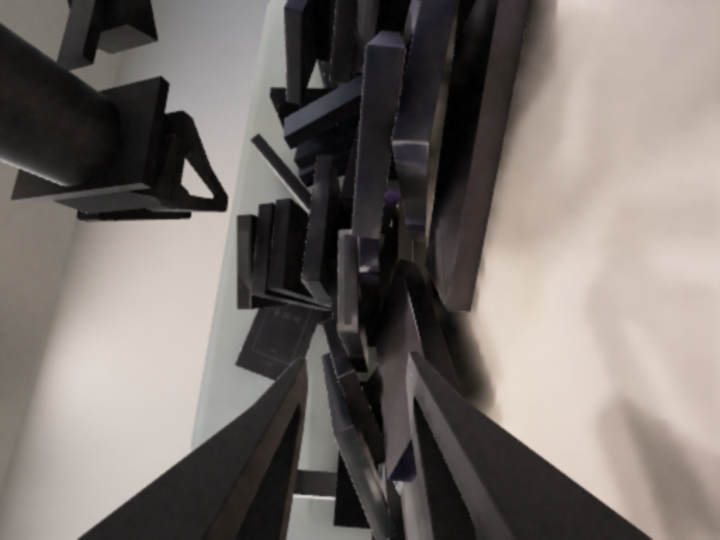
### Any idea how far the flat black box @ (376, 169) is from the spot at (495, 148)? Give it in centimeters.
7.1 centimeters.

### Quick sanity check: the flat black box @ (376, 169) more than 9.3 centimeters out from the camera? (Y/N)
Y.

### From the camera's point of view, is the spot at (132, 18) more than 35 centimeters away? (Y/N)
N.

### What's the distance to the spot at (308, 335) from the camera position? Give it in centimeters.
48.3 centimeters.

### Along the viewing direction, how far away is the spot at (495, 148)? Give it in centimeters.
17.8 centimeters.

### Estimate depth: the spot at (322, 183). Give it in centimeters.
33.2 centimeters.

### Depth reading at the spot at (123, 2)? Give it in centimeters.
18.9 centimeters.

